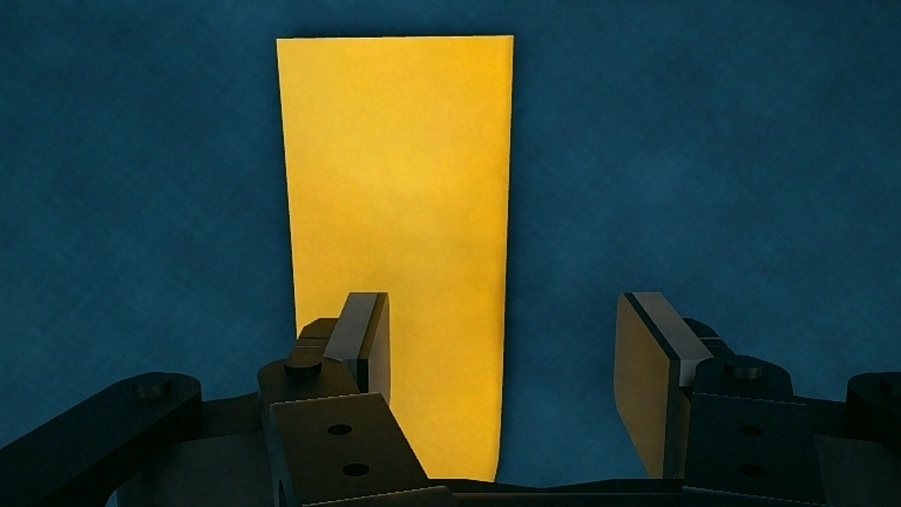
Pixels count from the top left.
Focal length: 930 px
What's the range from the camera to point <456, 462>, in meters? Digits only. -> 0.207
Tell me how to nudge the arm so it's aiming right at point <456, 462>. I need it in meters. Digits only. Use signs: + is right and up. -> -0.008, -0.038
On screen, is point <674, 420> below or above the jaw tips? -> below
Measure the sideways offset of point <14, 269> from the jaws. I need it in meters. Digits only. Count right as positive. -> -0.098
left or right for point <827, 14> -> right
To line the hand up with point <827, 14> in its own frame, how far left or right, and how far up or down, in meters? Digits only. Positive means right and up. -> 0.062, 0.058
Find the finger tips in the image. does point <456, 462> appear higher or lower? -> lower
